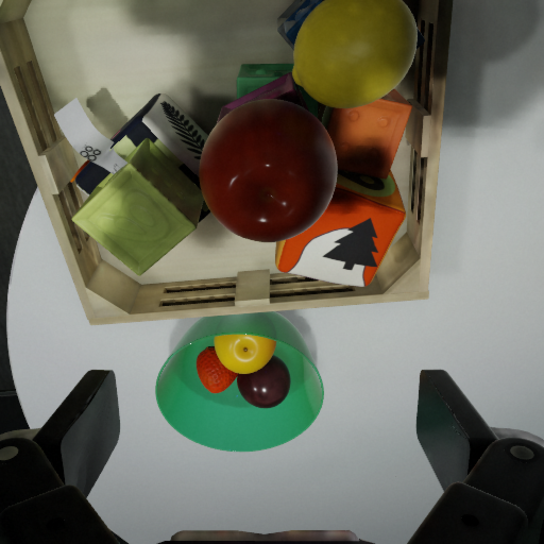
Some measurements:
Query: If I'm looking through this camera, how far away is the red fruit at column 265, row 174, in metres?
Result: 0.245
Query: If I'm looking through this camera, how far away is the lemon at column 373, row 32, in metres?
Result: 0.225
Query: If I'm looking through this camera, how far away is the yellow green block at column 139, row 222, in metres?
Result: 0.305
